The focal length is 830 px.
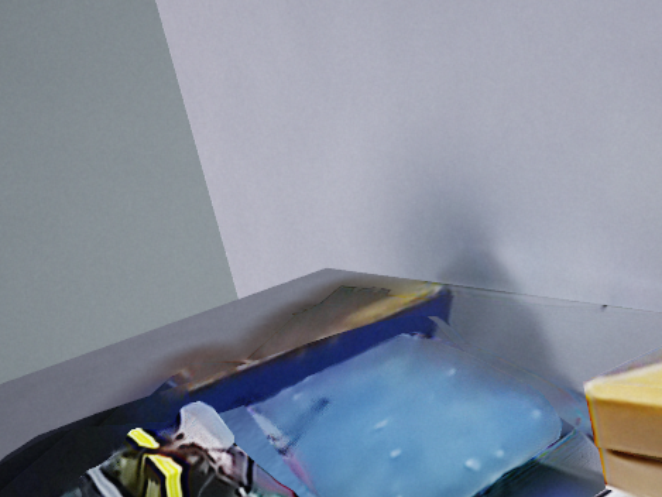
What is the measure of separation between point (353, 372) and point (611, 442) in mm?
527

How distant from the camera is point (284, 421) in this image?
88.6cm

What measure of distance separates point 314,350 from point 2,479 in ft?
1.509

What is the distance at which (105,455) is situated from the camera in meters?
0.893

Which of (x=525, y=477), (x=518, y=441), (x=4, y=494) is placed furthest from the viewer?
(x=4, y=494)

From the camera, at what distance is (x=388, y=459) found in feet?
2.479

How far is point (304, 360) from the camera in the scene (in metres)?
1.172

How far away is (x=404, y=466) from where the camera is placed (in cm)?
73.7

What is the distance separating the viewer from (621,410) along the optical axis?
464 millimetres

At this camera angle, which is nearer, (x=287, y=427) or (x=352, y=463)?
(x=352, y=463)

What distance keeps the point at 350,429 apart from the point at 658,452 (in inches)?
16.41

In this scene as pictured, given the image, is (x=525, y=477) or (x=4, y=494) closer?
(x=525, y=477)

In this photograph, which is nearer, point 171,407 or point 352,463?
point 352,463

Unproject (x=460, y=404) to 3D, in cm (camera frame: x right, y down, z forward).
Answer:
(13.1, 15.8, 82.8)

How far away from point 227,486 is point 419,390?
0.287 metres

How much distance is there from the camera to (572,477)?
0.756 meters

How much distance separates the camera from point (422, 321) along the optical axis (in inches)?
48.10

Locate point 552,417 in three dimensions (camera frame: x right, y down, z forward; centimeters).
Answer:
(20.5, 15.6, 75.5)

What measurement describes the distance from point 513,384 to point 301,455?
0.749ft

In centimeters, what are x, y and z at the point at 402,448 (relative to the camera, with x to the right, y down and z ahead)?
(6.8, 18.7, 77.0)

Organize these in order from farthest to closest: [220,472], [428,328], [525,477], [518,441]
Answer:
[428,328], [525,477], [518,441], [220,472]

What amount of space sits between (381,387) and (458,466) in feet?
0.718

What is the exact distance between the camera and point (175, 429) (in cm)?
76.3
